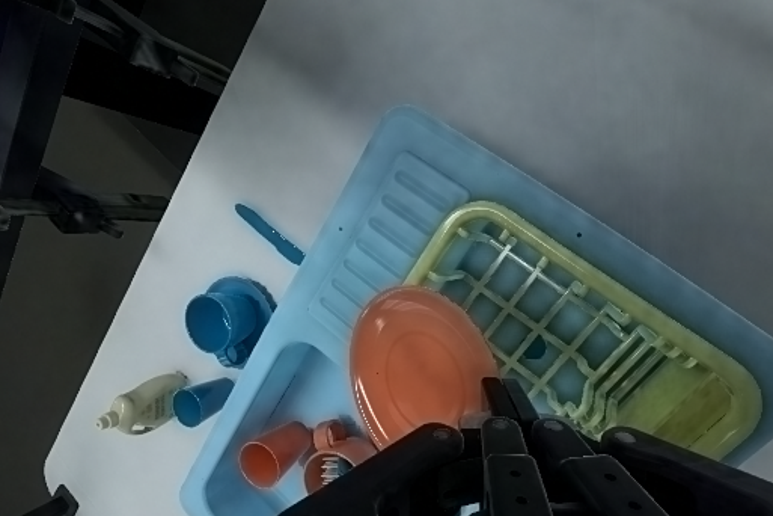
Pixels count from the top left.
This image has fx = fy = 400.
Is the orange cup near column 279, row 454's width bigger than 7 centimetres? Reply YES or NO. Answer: NO.
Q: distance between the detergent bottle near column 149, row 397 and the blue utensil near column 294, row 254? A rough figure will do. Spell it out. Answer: Twenty-three centimetres.
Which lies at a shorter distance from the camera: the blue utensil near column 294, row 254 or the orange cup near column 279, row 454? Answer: The orange cup.
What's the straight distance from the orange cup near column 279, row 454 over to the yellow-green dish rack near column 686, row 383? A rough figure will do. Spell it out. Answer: Twenty-eight centimetres.
